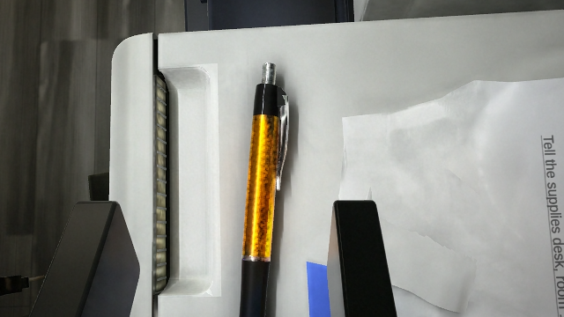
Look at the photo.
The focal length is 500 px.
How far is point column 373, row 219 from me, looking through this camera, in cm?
It's roughly 8 cm from the lens.
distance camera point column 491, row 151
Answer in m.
Approximately 0.22 m.
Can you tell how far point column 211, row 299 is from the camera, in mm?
219 mm, roughly.
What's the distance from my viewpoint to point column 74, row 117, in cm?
128 cm from the camera.
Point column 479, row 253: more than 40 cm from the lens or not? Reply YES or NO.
NO.
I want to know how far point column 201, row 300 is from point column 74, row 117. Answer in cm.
118 cm or so.
